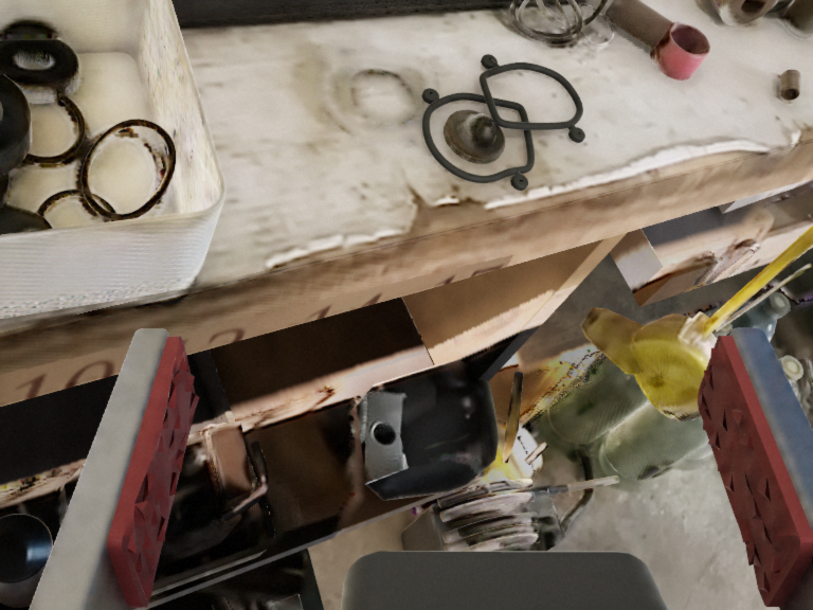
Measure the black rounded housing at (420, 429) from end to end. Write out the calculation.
True size: about 10.9 cm
Opposite edges: (360, 438), (496, 420)
Size in pixels = sqrt((496 - 360)^2 + (438 - 420)^2) = 137 px
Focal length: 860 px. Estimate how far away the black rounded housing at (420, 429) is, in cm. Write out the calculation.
Depth = focal length * true size / size in pixels = 860 * 10.9 / 137 = 68.4 cm
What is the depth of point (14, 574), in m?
0.49
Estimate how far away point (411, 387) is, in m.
0.65
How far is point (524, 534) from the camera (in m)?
1.05
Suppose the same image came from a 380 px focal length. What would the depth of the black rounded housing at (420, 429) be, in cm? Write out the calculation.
Depth = focal length * true size / size in pixels = 380 * 10.9 / 137 = 30.2 cm
